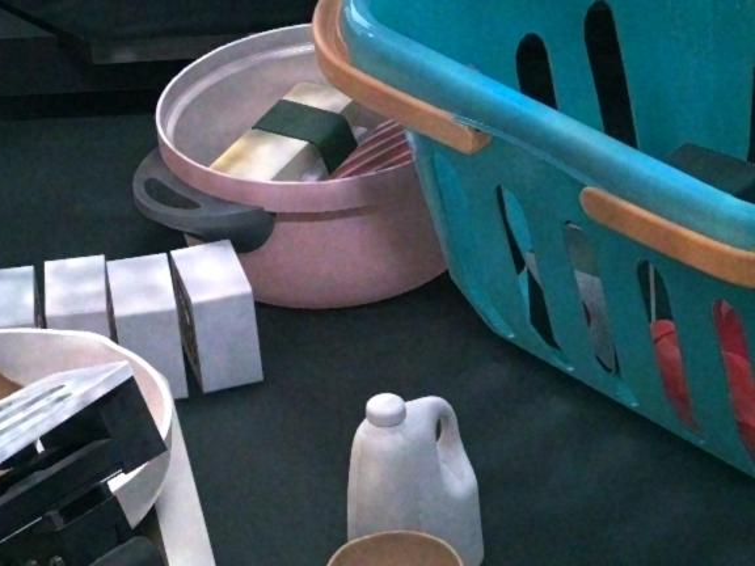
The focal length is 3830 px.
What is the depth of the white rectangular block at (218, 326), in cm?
130.3
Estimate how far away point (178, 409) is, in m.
1.280
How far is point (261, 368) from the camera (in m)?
1.284
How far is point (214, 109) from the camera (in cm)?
137.4
